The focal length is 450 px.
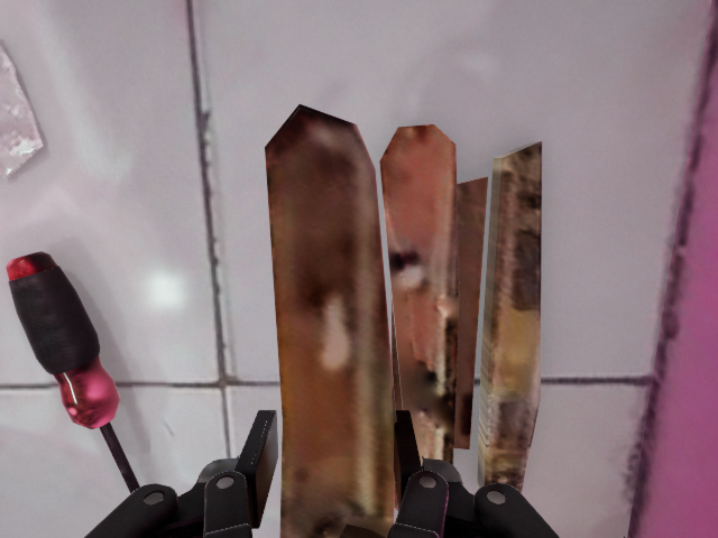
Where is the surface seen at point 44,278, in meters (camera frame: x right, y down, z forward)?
(-0.177, 0.005, 0.253)

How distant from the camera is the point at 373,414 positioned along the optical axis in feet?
0.540

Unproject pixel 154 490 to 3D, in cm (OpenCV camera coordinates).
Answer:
(-5.8, 6.3, 12.8)

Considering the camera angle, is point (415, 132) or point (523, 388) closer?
point (415, 132)

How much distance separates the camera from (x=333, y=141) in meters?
0.141

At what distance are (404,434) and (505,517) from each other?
1.84 inches

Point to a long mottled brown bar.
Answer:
(509, 308)

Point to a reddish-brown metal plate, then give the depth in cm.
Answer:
(422, 246), 24.9 cm

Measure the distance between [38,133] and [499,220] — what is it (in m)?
0.267

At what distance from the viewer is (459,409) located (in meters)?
0.279

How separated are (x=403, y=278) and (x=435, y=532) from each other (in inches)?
6.07

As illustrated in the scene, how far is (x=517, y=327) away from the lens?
26.1 centimetres

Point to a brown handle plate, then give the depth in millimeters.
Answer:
[336,287], 152 millimeters

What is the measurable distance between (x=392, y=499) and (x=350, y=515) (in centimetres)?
1.8

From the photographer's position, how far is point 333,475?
0.561 feet

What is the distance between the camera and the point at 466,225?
255 mm

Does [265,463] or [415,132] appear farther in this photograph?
[415,132]

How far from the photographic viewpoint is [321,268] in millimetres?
151

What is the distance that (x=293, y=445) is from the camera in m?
0.168

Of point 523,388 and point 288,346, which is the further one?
point 523,388
